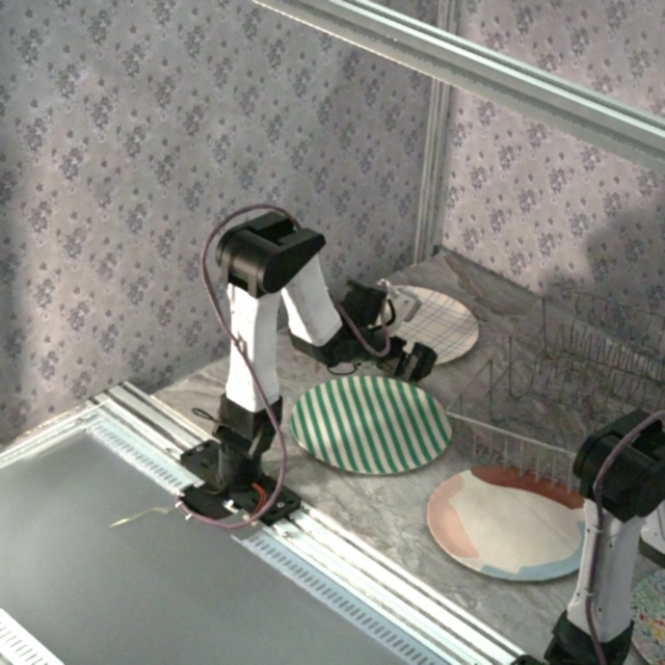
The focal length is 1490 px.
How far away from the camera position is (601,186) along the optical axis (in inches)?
99.77

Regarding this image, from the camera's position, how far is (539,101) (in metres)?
1.201

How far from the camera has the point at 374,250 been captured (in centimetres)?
276.2

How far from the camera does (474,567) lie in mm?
2070

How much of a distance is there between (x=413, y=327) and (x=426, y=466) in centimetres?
37.9

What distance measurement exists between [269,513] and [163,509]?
15.3cm

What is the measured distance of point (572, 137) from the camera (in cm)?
254.0

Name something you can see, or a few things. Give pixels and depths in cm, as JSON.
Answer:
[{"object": "grey wire dish rack", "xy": [505, 445], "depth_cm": 218.3}]

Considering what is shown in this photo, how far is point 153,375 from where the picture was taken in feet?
8.057

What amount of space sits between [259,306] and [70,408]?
484 millimetres

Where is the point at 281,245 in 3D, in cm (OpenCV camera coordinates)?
(-7.1, -11.9, 204.9)

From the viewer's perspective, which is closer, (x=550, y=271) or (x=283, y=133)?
(x=283, y=133)

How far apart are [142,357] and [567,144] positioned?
2.653 ft

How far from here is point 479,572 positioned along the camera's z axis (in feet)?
6.814

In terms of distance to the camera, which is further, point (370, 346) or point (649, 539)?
point (370, 346)

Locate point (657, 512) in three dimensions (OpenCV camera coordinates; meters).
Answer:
(0.382, 0.212, 1.756)

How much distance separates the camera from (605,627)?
69.07 inches

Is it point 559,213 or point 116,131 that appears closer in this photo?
point 116,131
